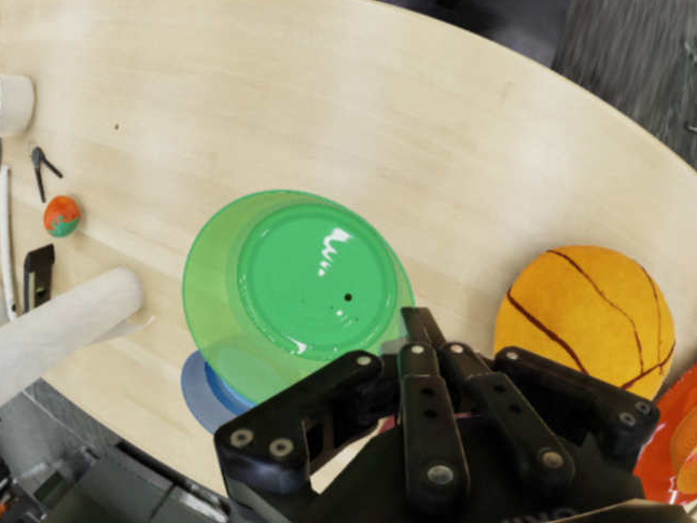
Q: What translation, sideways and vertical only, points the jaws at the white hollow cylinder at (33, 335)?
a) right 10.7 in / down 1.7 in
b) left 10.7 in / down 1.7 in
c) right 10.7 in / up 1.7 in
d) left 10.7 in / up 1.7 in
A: b)
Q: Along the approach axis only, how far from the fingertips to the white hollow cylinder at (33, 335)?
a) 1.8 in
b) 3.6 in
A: a)
